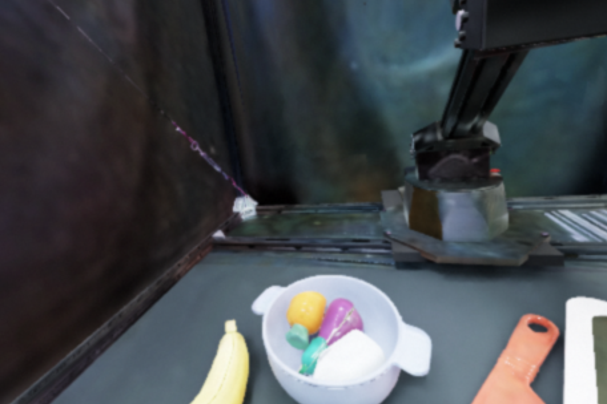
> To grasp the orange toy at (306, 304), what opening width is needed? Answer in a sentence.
Width-wise, the orange toy at (306, 304) comes in at 4 cm.
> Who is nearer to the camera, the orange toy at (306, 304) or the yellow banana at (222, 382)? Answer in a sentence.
The nearer to the camera, of the orange toy at (306, 304) and the yellow banana at (222, 382), is the yellow banana.
